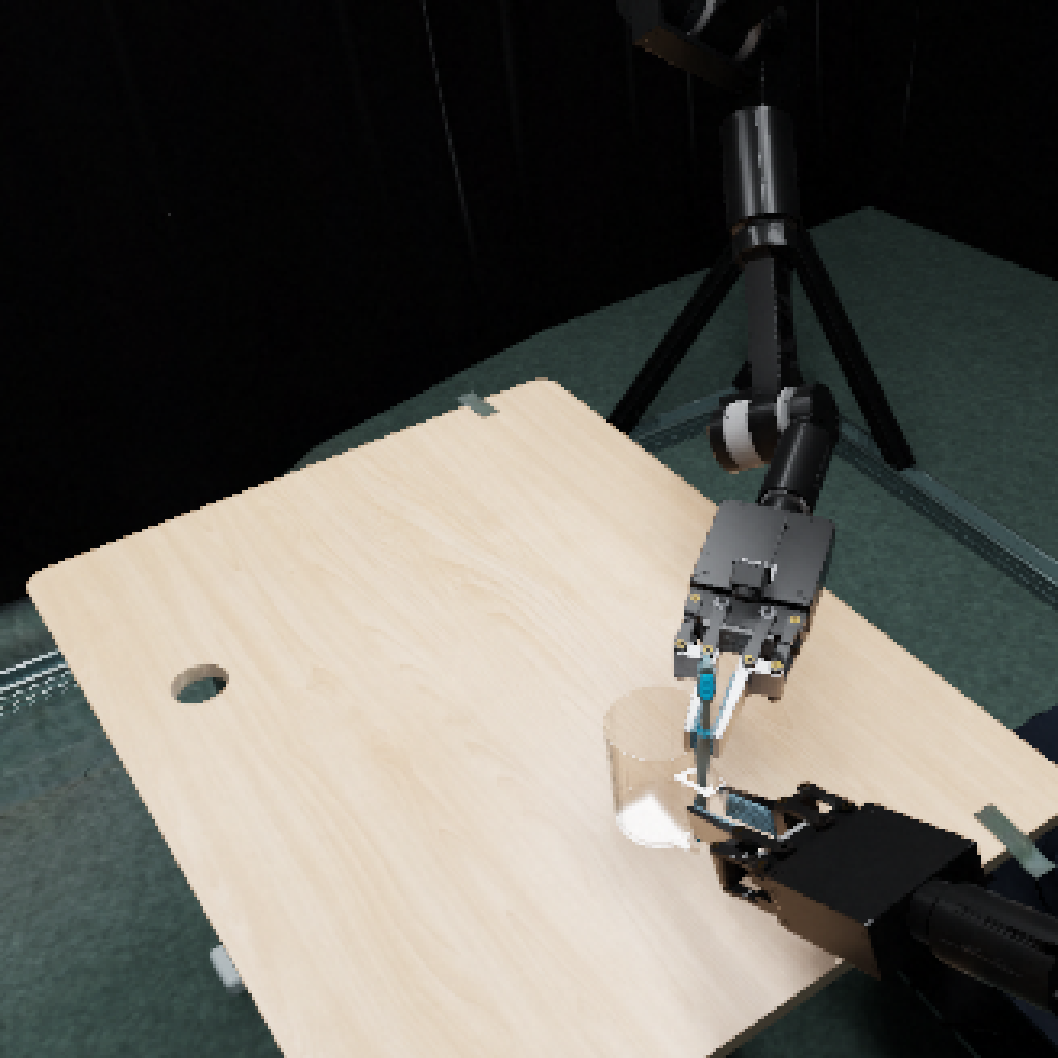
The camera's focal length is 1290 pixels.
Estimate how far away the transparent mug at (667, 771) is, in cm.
97.2
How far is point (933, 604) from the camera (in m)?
2.141
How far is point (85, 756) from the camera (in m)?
1.950
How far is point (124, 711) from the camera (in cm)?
110.0
